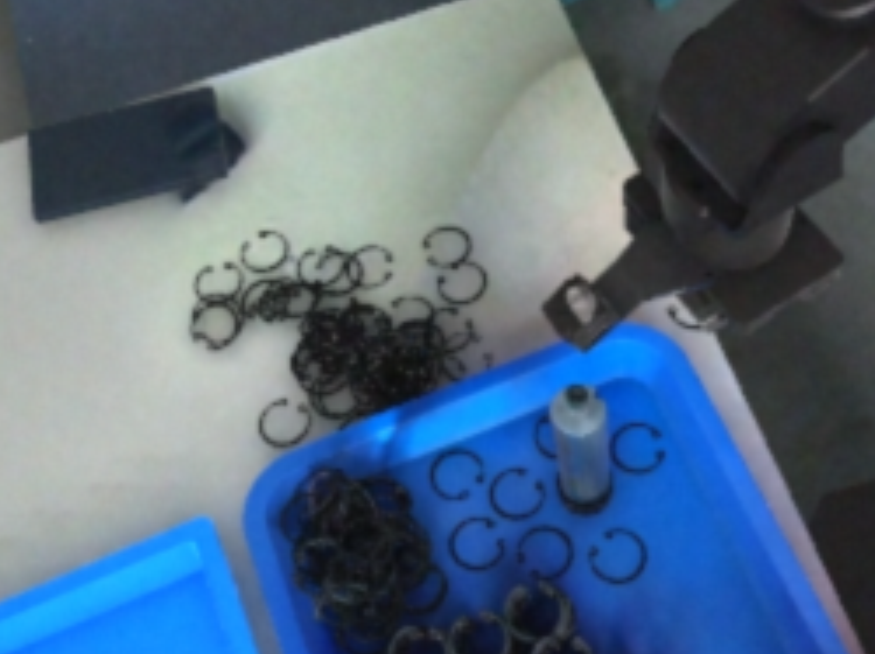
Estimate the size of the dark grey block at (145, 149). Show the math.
Real size ≈ 14.8 cm
Endpoints: (32, 177), (219, 131)
Size in pixels = sqrt((219 - 32)^2 + (177 - 131)^2) = 193 px
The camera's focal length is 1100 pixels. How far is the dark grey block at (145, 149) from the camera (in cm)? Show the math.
Depth = focal length * real size / size in pixels = 1100 * 14.8 / 193 = 84.4 cm
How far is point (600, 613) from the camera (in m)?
0.69
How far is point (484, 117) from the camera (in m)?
0.85
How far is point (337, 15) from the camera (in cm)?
188.9
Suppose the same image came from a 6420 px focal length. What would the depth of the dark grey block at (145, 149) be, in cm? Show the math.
Depth = focal length * real size / size in pixels = 6420 * 14.8 / 193 = 492.3 cm
